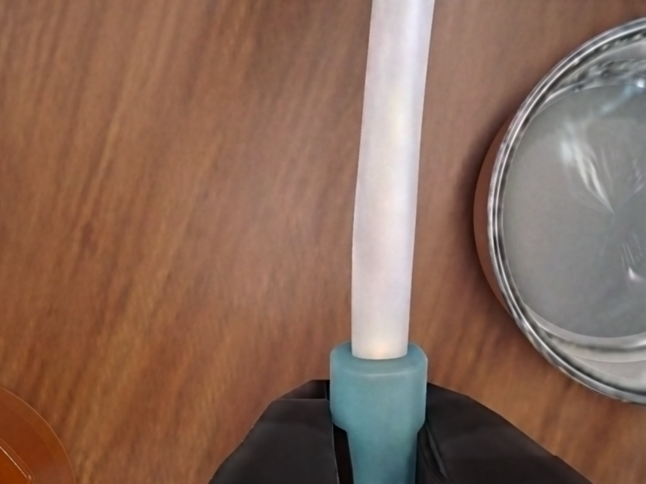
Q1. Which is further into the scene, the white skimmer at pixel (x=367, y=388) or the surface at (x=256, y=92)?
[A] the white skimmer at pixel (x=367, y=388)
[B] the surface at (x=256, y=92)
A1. [B] the surface at (x=256, y=92)

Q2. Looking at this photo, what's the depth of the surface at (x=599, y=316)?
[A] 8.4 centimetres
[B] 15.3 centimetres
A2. [B] 15.3 centimetres

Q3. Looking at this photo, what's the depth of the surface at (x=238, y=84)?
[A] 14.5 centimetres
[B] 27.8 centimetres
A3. [A] 14.5 centimetres

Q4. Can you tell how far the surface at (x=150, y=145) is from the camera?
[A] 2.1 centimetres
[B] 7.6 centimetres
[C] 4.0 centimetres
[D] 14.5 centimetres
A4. [D] 14.5 centimetres

